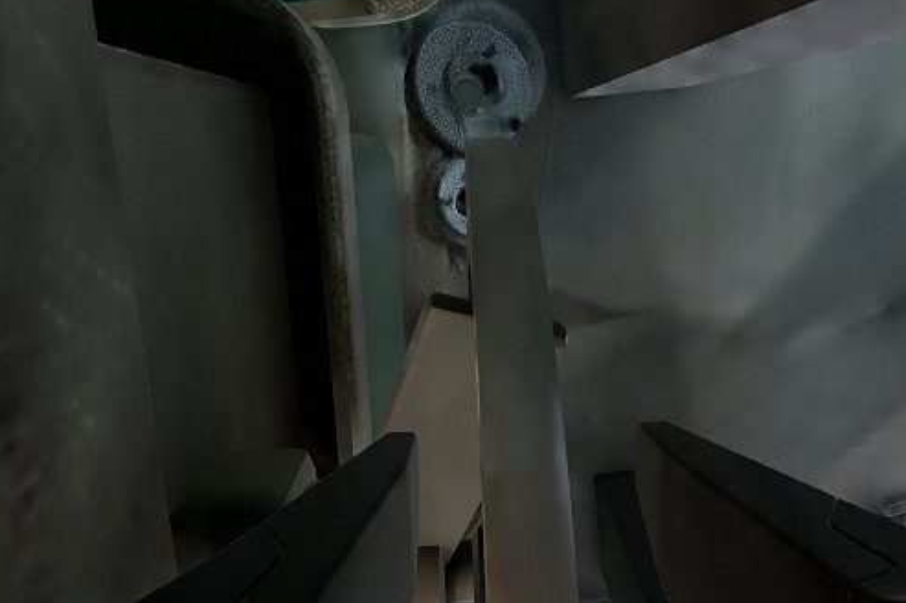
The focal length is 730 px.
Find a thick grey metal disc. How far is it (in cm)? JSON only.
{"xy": [504, 68], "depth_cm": 74.7}
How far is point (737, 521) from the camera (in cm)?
7.4
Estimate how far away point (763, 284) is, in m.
0.89
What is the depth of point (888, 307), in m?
0.91
